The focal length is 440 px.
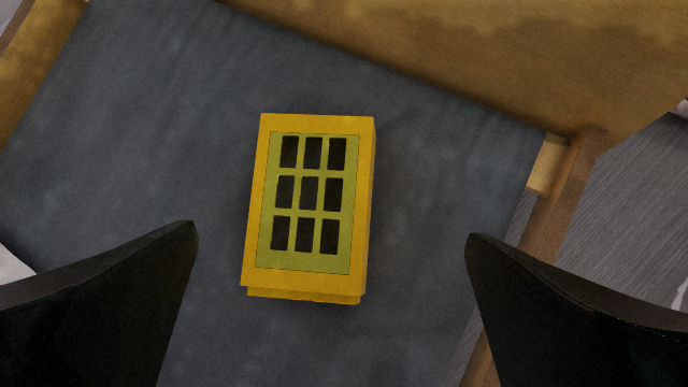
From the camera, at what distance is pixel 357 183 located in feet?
0.756

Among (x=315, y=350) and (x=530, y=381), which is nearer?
(x=530, y=381)

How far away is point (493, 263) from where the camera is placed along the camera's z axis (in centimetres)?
12.3

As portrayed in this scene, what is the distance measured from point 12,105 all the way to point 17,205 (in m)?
0.073

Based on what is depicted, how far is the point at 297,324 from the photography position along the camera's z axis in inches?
10.24

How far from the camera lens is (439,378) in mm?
243

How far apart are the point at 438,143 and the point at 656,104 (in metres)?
0.107

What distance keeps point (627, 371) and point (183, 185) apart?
0.867 ft

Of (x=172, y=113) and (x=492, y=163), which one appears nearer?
(x=492, y=163)

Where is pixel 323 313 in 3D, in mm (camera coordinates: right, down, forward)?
(-12, 71, 259)

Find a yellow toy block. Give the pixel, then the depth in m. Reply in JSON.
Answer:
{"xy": [330, 288], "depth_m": 0.221}

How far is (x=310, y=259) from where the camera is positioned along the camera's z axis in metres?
0.226

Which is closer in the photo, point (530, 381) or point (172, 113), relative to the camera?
point (530, 381)

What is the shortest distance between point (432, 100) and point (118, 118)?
210 mm

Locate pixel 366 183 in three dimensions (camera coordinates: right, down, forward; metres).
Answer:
(0.012, -0.005, 0.230)

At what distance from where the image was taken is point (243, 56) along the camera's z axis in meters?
0.291

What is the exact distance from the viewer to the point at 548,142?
257 mm

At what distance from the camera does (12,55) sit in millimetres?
295
